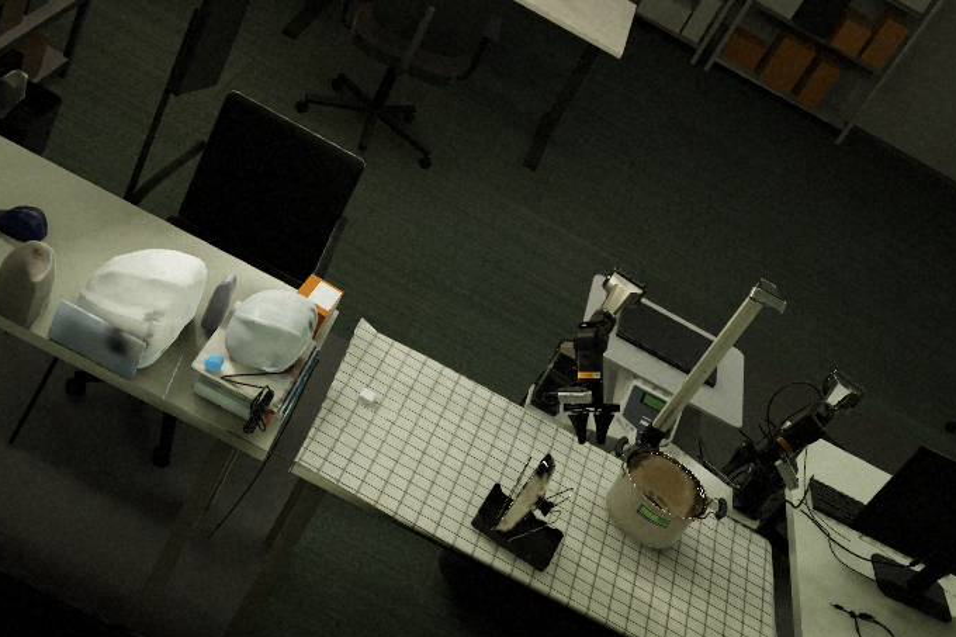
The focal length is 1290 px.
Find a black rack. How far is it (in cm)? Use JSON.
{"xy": [525, 543], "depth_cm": 290.4}
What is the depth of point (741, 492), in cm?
302.4
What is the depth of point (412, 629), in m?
3.610
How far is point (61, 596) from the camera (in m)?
3.130
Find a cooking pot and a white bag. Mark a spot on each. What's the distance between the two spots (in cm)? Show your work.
Cooking pot: at (657, 484), depth ≈ 323.5 cm
White bag: at (162, 288), depth ≈ 272.9 cm
Difference across the image ≈ 123.0 cm
Depth difference = 323.5 - 272.9 = 50.6 cm
Straight-line distance = sqrt(difference across the image^2 + depth difference^2) = sqrt(123.0^2 + 50.6^2) = 133.0 cm
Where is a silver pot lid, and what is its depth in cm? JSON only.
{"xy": [519, 509], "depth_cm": 276.8}
